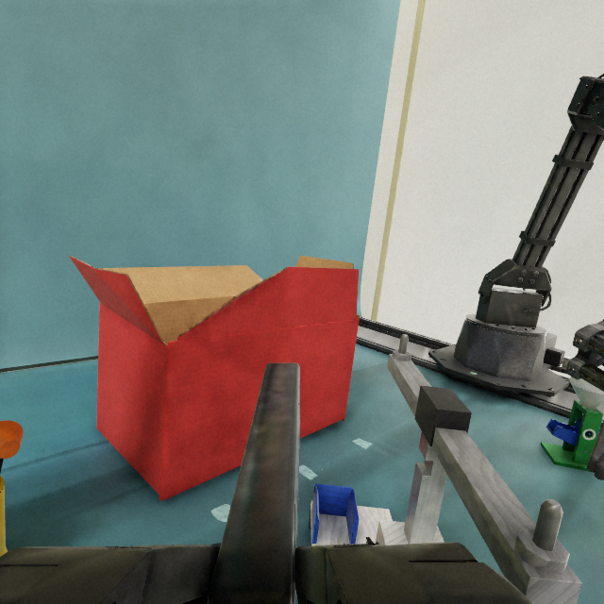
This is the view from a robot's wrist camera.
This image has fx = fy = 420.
Q1. What's the depth of the spot at 428,469 in this frame in metres?
A1. 0.207 metres

Q2. Answer this for the image: the black usb hub located at 250,569 closer to the camera than the box located at 204,399? (Y/N)
A2. Y

Q3. Work out how far the spot at 111,174 is from the camera's viewpoint. Use metres.
A3. 0.608 metres

Q4. Estimate depth: the spot at 0,328. Use metres.
A4. 0.545 metres

Q5. What's the camera's distance to the spot at 144,382 in metres?
A5. 0.347 metres

Q6. Distance of the spot at 528,343 from the lens in metres?
A6. 0.647 metres

